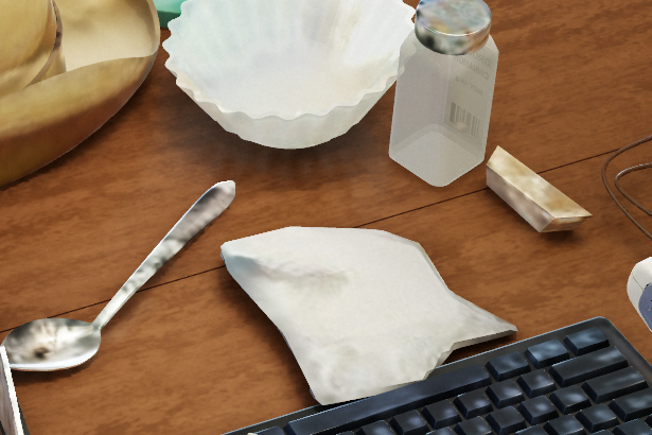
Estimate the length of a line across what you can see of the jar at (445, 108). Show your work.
Physical span ≈ 5.5 cm
Edges: (394, 103), (490, 113)
Apparent span = sqrt((490 - 394)^2 + (113 - 103)^2) = 97 px
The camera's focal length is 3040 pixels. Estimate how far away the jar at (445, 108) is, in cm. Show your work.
Distance = focal length * physical span / apparent span = 3040 * 5.5 / 97 = 172.4 cm
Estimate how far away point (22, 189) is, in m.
1.73
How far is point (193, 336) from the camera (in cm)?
164.6
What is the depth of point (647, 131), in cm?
179.0
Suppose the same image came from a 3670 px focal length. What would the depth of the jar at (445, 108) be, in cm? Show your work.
Distance = focal length * physical span / apparent span = 3670 * 5.5 / 97 = 208.1 cm
